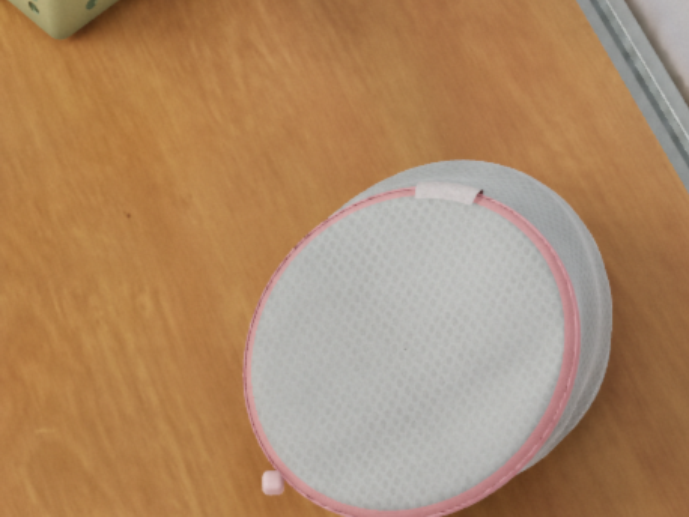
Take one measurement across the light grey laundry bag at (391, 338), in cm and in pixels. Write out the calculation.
Actual span ~ 17.9 cm
Edge pixels: (246, 338), (610, 338)
Span in the image = 610 - 246 = 364 px
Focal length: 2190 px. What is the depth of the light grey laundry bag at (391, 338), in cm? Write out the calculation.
Distance = focal length * actual span / span in the image = 2190 * 17.9 / 364 = 107.7 cm
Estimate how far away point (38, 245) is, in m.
1.164
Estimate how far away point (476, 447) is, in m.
1.000
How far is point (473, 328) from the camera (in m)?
1.012
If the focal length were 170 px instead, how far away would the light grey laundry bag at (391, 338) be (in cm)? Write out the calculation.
Distance = focal length * actual span / span in the image = 170 * 17.9 / 364 = 8.4 cm
